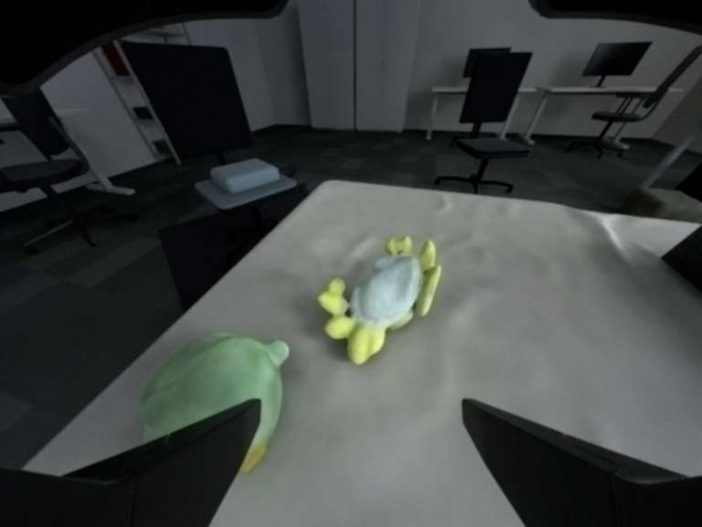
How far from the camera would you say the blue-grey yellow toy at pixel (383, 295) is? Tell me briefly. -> Maybe 18.5cm.
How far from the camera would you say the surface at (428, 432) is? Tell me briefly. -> Maybe 15.3cm.
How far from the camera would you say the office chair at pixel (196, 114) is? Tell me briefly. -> Maybe 111.4cm.
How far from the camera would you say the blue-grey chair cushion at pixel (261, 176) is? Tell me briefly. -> Maybe 115.3cm.
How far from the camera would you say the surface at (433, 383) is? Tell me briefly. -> Maybe 17.6cm.
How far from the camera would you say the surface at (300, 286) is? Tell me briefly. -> Maybe 26.1cm.
